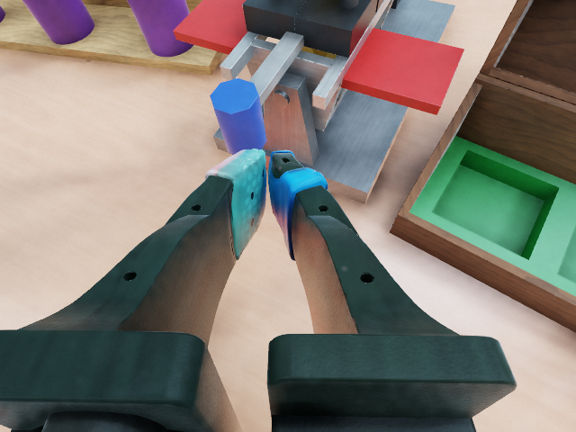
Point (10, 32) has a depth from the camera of 277 millimetres.
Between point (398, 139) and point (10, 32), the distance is 318 millimetres.
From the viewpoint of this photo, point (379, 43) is 152 millimetres away.
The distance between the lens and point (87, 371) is 40 millimetres.
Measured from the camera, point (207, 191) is 85 millimetres away.
